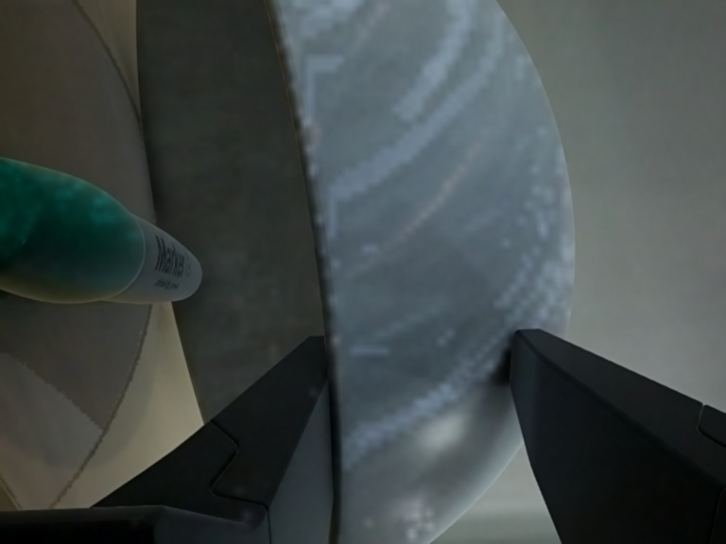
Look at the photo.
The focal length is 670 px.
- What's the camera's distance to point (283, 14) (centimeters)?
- 8.5 cm
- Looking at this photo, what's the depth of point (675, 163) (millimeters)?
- 770 mm
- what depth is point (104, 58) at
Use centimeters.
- 18.7 cm
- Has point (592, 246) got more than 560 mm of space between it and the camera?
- yes
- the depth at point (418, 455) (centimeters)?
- 10.0 cm
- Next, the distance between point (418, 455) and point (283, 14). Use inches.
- 2.5 in
